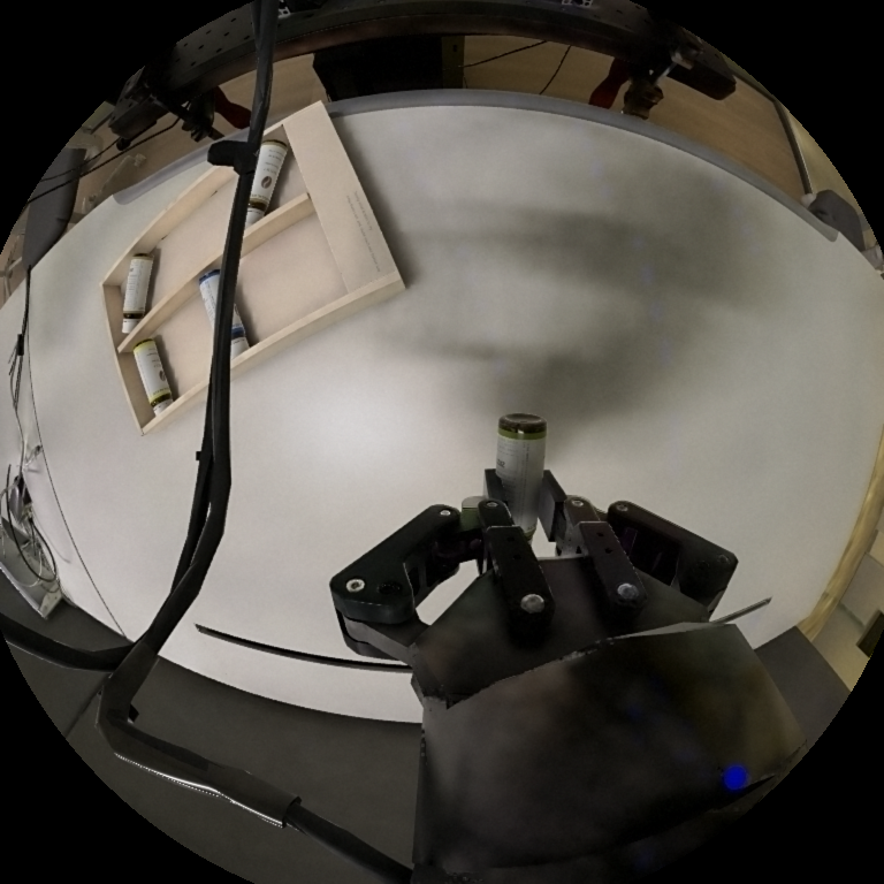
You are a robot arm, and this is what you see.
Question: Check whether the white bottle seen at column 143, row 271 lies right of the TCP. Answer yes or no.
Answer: No.

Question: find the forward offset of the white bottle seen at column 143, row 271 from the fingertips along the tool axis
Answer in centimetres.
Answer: About 5.9 cm.

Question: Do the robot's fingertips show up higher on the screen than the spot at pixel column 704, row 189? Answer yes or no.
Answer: No.

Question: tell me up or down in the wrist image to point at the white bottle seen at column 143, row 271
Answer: Up.

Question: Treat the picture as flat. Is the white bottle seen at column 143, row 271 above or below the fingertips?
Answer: Above.

